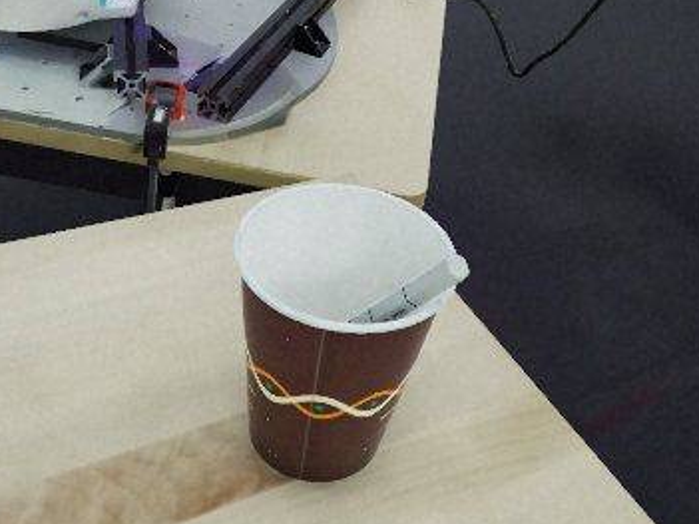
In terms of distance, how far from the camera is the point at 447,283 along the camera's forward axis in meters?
0.344

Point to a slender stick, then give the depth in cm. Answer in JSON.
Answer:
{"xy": [389, 303], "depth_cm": 36.5}

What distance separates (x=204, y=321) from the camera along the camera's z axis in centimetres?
48.3

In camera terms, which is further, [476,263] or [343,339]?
[476,263]

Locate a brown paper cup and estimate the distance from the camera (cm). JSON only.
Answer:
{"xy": [295, 277], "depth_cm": 42.2}

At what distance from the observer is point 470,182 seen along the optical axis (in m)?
2.165

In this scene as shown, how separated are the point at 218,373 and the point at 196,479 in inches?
2.38

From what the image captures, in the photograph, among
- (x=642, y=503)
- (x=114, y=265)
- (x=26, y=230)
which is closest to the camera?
(x=114, y=265)

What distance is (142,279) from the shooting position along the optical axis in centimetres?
49.9

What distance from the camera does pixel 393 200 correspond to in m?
0.400

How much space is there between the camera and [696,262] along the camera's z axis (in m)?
2.053

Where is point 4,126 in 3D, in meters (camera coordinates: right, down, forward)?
(-0.251, -0.100, 0.715)

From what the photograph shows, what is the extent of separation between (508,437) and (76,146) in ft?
1.381

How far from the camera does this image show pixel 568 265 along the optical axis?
6.494 feet

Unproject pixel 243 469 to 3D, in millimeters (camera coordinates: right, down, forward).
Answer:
(-45, 89, 418)

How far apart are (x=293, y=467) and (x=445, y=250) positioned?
0.375 ft

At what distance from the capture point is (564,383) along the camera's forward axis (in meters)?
1.715

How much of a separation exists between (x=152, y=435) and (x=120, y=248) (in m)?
0.127

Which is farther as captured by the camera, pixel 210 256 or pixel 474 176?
pixel 474 176
